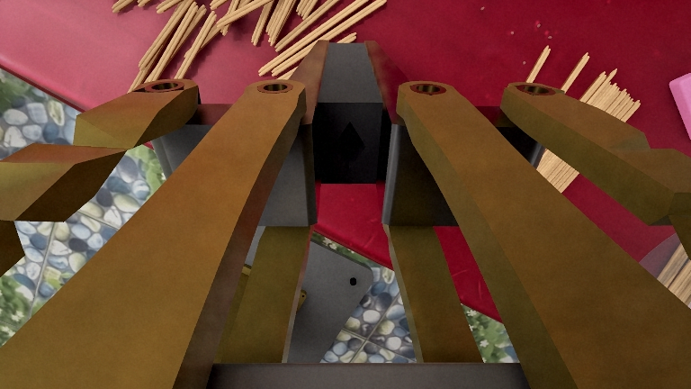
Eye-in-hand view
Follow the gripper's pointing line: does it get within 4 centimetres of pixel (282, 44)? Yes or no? yes
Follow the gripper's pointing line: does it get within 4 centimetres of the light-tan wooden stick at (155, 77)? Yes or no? no
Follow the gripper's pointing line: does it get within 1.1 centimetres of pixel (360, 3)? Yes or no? no
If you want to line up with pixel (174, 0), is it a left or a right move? left
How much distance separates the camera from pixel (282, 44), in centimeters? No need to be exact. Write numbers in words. thirteen centimetres
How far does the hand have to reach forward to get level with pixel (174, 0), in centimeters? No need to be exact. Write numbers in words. two centimetres
